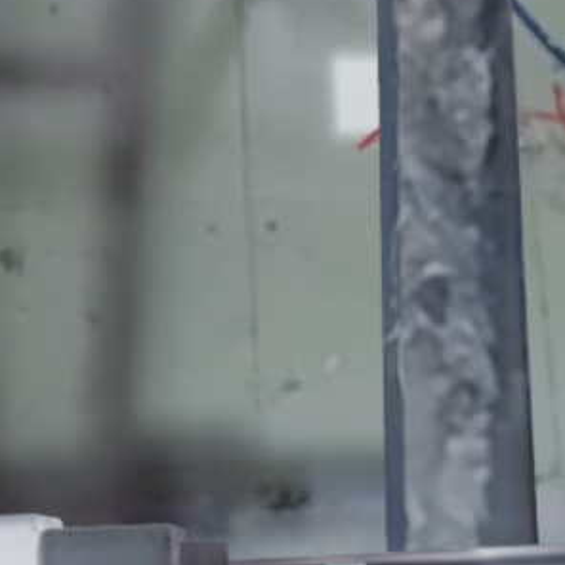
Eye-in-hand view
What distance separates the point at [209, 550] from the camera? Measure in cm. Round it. Somewhere near 14 cm.
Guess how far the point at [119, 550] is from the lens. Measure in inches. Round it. That's 5 in.
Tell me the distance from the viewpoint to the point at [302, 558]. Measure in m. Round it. 0.22 m, roughly.
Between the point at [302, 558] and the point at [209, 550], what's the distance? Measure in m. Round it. Roughly 0.08 m.
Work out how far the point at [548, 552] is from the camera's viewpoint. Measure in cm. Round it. Close to 22 cm.
